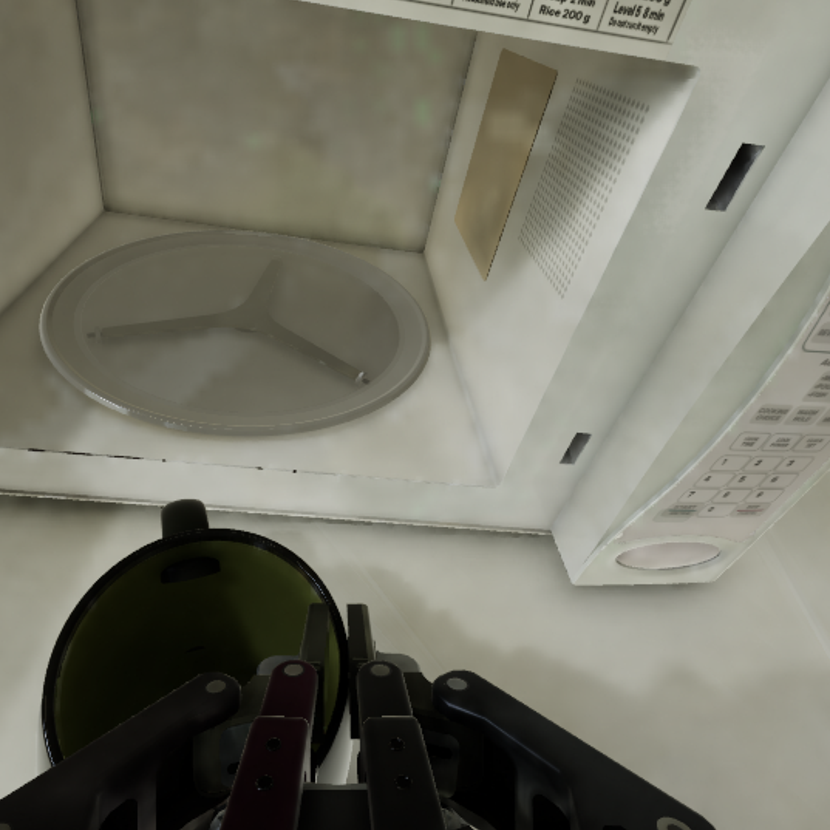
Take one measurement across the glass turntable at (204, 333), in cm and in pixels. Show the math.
Actual size ~ 29.0 cm
Edge pixels: (40, 333), (431, 333)
Size in the image = 431 - 40 = 391 px
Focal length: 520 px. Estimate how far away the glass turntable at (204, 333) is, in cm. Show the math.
Depth = focal length * actual size / size in the image = 520 * 29.0 / 391 = 38.6 cm
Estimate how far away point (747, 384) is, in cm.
21.6
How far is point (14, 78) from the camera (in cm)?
36.3
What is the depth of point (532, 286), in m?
0.289
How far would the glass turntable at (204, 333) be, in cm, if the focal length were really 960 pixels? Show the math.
Depth = focal length * actual size / size in the image = 960 * 29.0 / 391 = 71.2 cm
